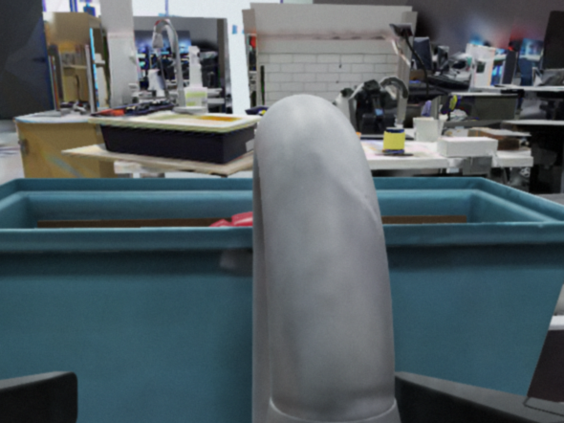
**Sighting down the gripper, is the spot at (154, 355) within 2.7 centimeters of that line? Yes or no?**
No

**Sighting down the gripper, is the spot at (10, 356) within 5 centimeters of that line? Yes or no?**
No

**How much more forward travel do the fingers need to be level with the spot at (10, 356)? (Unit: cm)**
9.3 centimeters.

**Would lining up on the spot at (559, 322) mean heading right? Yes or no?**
Yes

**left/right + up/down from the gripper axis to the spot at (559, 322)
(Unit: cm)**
The in-plane displacement from the gripper axis to the spot at (559, 322) amounts to 15.9 centimeters to the right and 1.4 centimeters down.

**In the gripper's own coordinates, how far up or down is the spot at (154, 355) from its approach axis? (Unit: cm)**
In the tool frame, the vertical correction needed to align with the spot at (154, 355) is 1.7 centimeters down.

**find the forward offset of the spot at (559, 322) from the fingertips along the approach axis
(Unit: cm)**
Something like 15.5 centimeters.

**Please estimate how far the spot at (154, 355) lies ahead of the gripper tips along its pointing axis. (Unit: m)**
Still 0.098 meters.

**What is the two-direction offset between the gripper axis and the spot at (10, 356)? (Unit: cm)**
Move 9.4 centimeters to the left and 1.6 centimeters down.

